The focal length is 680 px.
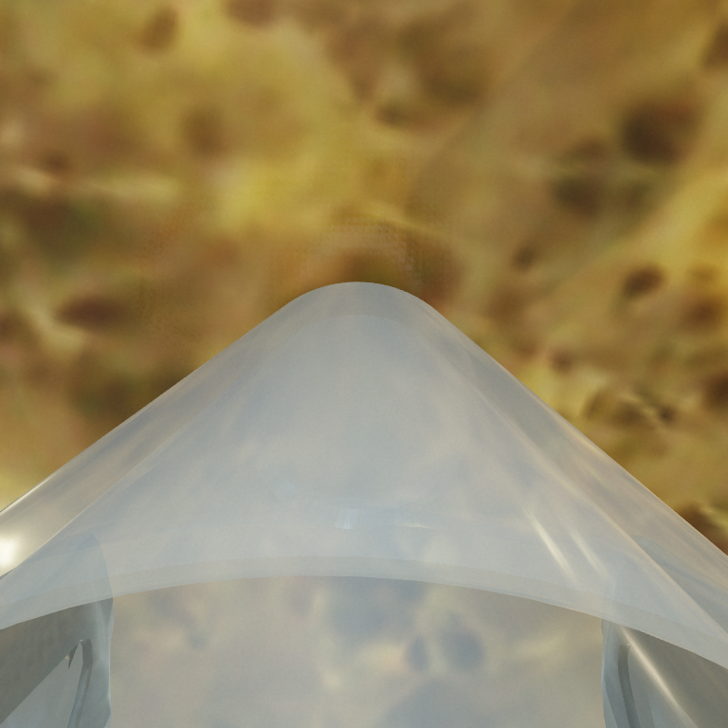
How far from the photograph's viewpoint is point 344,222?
8.48 inches

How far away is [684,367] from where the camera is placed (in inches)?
8.92

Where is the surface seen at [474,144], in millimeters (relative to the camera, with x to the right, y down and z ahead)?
(34, -68, 210)

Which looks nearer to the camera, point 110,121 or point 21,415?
point 110,121

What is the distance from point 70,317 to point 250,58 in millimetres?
99

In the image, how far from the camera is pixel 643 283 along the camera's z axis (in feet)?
0.723

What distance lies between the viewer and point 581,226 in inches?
8.51

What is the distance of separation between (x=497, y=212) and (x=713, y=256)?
71 mm

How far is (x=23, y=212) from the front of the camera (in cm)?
21.4

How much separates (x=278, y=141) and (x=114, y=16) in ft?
0.194

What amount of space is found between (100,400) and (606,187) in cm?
17.7

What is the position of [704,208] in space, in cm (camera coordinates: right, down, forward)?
(10.7, -4.9, 21.5)

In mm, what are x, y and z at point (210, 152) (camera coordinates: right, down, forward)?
(-47, -65, 210)

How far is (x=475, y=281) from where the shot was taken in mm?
220

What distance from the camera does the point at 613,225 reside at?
0.216m

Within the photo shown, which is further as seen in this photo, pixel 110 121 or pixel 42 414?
pixel 42 414

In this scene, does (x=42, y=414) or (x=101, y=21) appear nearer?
(x=101, y=21)

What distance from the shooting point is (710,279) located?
0.220m

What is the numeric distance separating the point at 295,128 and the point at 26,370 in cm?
11.8

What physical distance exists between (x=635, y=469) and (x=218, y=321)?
0.150 meters

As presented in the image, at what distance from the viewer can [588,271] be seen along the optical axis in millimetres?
219
